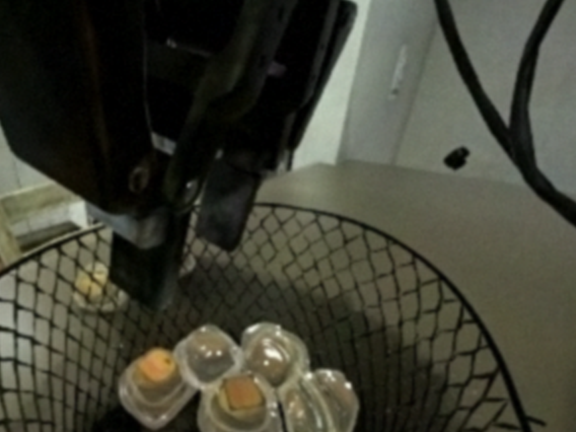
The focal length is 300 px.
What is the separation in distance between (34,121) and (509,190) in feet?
2.89

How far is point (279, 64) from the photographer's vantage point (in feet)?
0.30

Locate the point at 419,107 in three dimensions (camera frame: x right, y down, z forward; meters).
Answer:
(0.444, -0.423, 1.418)

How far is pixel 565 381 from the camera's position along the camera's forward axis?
27.0 centimetres

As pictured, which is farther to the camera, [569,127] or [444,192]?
[569,127]

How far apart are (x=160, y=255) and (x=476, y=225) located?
558 mm

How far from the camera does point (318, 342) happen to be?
0.811 feet

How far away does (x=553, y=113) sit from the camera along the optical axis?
4.205 ft

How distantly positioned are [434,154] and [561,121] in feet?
1.08

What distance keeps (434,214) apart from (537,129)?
3.097ft

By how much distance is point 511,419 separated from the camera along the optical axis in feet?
0.74

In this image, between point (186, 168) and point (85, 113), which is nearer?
point (85, 113)

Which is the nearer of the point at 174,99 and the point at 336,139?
the point at 174,99

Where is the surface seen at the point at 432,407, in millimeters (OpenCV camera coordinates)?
(79, 120, 219)

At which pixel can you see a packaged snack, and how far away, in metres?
(162, 375), 0.147 metres

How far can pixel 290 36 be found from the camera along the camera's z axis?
0.09 metres

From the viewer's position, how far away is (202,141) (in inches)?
2.44

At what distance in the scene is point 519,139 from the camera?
0.523 ft
